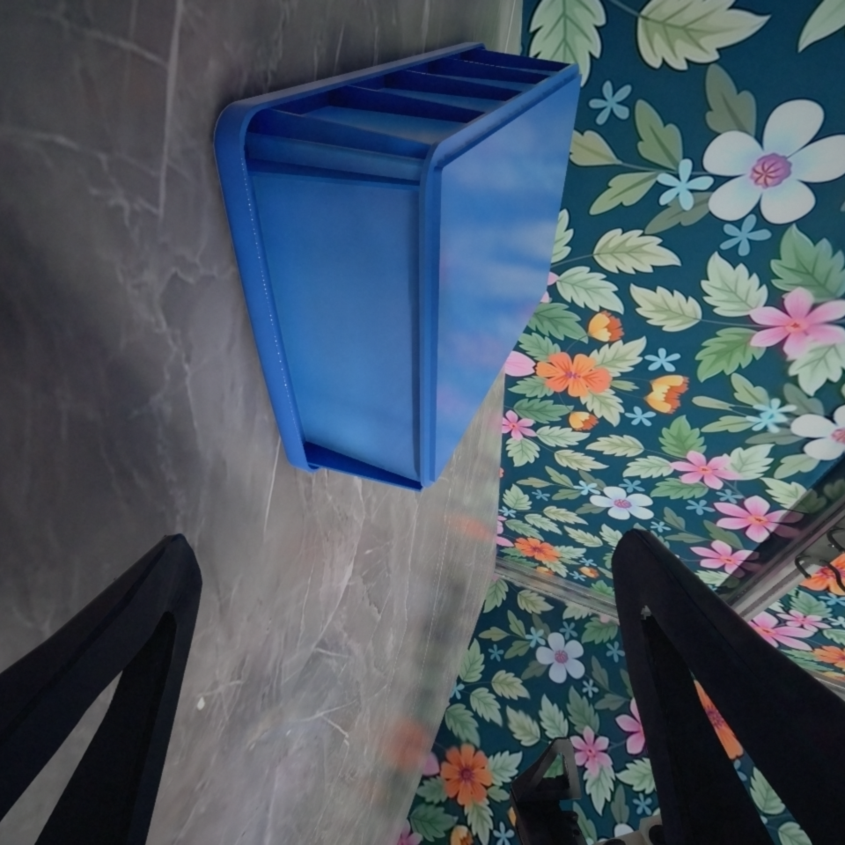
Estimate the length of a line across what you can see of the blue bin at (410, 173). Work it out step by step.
True size ≈ 15.9 cm
Edge pixels: (336, 471), (405, 58)
Size in pixels = √((405 - 336)² + (471 - 58)²) = 419 px
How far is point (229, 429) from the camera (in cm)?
17.2
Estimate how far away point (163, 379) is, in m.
0.141
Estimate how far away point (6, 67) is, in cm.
9.1
